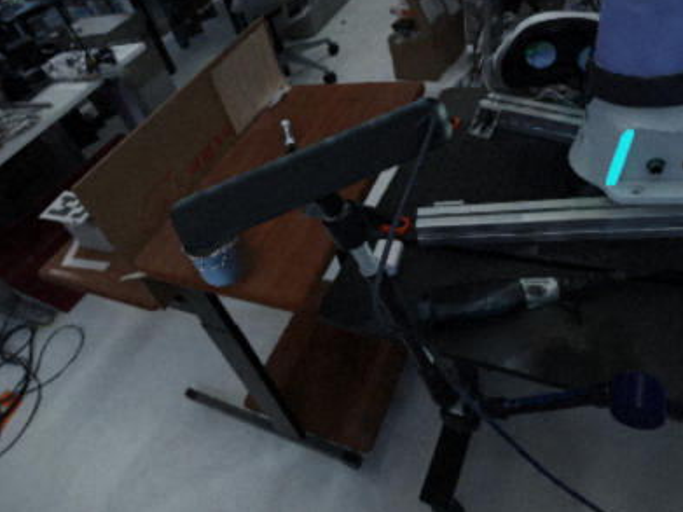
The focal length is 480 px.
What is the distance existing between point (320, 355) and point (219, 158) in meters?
0.69

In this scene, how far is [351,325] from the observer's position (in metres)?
0.64

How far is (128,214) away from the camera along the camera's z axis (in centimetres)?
80.0

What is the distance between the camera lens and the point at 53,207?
1026 mm

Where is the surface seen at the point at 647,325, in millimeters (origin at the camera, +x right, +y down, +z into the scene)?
(330, 76, 561)

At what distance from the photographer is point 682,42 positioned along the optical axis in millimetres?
490

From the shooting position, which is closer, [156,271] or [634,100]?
[634,100]

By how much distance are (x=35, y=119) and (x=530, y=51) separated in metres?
1.77

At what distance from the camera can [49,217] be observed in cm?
99.8

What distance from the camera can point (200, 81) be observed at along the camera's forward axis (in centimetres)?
90.1

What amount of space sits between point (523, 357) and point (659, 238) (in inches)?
9.37

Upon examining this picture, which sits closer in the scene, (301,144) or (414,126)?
(414,126)

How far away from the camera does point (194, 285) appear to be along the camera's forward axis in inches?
29.69

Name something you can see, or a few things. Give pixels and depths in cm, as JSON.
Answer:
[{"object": "brown cardboard panel", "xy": [191, 144], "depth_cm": 91.0}]

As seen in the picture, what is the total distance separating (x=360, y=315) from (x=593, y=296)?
27.9 cm

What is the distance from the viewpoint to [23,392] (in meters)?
1.72

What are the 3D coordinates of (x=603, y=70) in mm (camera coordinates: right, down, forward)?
(282, -204, 548)

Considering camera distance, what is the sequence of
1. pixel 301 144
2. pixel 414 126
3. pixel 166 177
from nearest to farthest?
pixel 414 126 → pixel 166 177 → pixel 301 144
